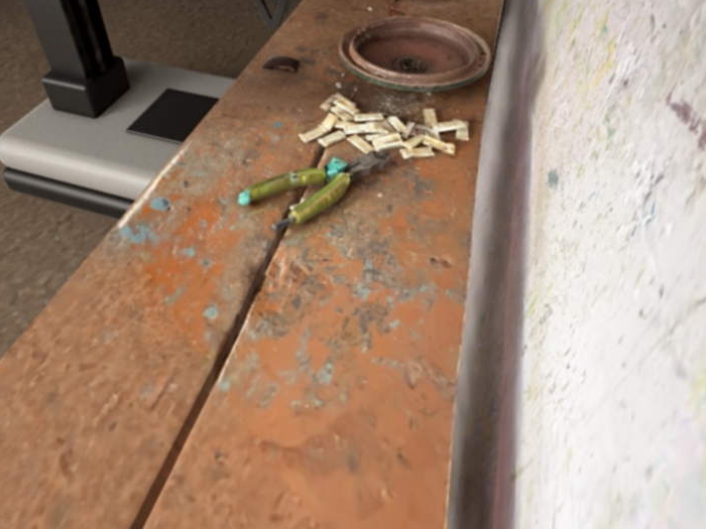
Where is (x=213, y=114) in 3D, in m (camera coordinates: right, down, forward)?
(-0.179, -0.192, 0.586)

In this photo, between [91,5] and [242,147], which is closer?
[242,147]

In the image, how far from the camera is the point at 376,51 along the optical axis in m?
0.695

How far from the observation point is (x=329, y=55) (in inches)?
28.15

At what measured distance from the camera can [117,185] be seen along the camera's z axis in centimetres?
97.2

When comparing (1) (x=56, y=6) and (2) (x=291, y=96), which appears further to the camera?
(1) (x=56, y=6)

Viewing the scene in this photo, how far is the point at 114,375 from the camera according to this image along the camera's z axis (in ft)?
1.160

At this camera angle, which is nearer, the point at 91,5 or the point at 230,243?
the point at 230,243

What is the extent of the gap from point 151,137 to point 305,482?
0.935 meters

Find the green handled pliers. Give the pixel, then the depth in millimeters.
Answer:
[366,164], 528 millimeters

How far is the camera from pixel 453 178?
544 millimetres

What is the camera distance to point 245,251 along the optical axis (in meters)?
0.451

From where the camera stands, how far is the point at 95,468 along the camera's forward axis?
1.019 feet

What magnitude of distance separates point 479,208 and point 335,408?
0.750m

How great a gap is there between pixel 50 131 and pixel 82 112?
0.278 feet

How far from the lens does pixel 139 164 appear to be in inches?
38.22

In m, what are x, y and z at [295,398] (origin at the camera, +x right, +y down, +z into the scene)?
(-0.045, 0.102, 0.359)

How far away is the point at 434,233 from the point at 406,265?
5.3 centimetres
